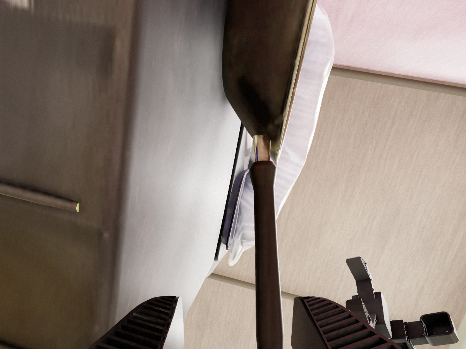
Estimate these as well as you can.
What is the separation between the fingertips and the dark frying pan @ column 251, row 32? 19.5 centimeters
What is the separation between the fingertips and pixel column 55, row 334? 11.3 centimeters
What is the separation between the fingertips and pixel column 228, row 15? 22.4 centimeters
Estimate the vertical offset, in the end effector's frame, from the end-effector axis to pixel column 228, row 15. up by 14.8 centimeters
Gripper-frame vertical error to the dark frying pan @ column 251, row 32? up by 13.1 centimeters
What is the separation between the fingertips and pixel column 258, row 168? 14.9 centimeters
